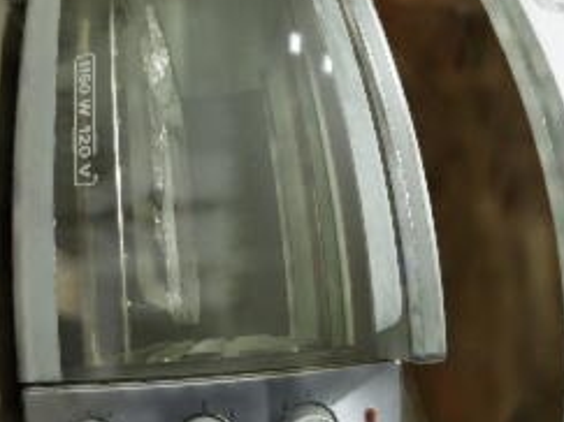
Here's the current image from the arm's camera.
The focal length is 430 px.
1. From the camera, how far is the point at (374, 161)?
29.0 centimetres.
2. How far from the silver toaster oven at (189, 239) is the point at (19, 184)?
12.1 centimetres.
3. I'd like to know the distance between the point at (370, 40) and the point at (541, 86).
18.0 centimetres.
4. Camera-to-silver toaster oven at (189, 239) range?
25.4 centimetres.
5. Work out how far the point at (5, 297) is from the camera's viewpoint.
25.7 centimetres.
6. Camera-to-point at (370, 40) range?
25.4 centimetres.
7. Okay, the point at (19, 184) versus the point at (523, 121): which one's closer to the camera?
The point at (19, 184).
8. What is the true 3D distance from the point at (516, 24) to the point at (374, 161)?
21.3 centimetres.
